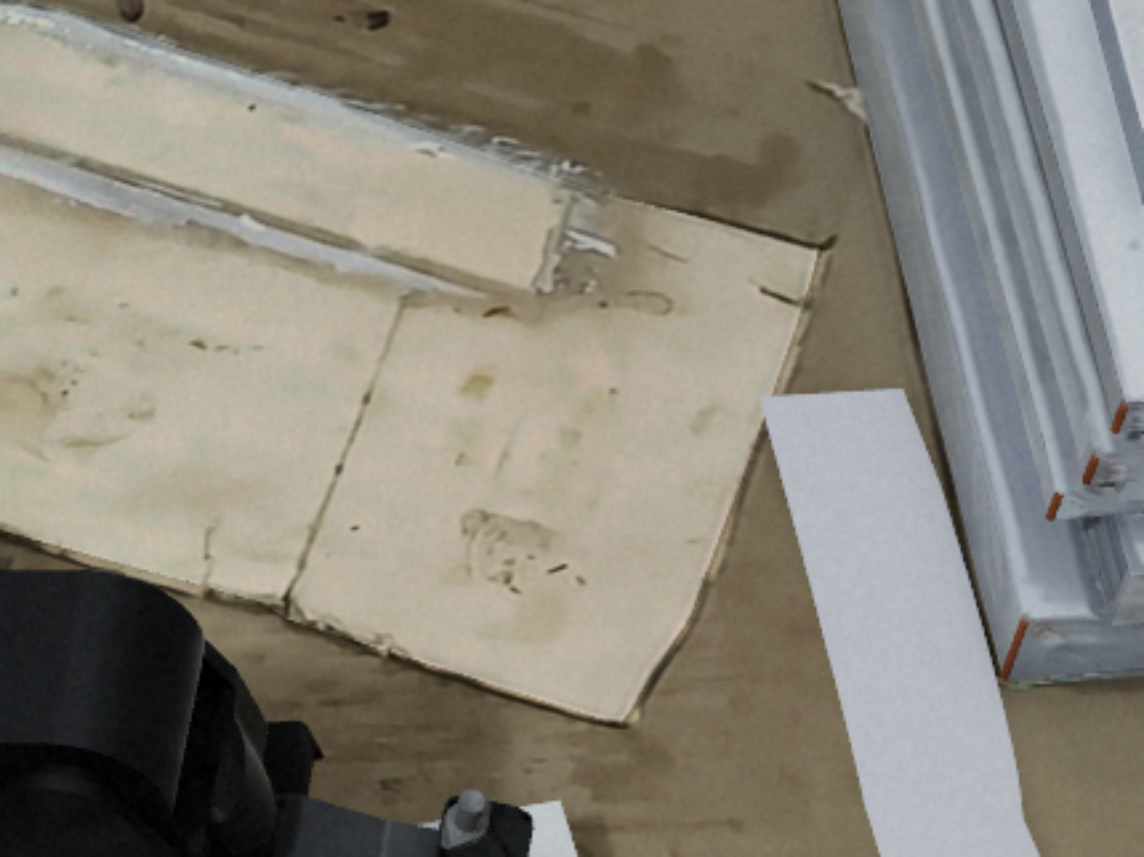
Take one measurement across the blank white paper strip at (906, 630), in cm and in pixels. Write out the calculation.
Actual span ≈ 5.5 cm
Endpoints: (827, 651), (978, 612)
Span in pixels = sqrt((978 - 827)^2 + (651 - 612)^2) = 156 px
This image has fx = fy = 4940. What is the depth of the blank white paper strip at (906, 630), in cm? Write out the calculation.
Distance = focal length * actual span / span in pixels = 4940 * 5.5 / 156 = 174.2 cm
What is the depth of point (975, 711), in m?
1.659
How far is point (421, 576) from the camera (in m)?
1.669
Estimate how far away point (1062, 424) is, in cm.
161.5
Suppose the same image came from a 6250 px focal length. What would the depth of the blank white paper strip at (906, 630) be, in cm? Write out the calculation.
Distance = focal length * actual span / span in pixels = 6250 * 5.5 / 156 = 220.4 cm
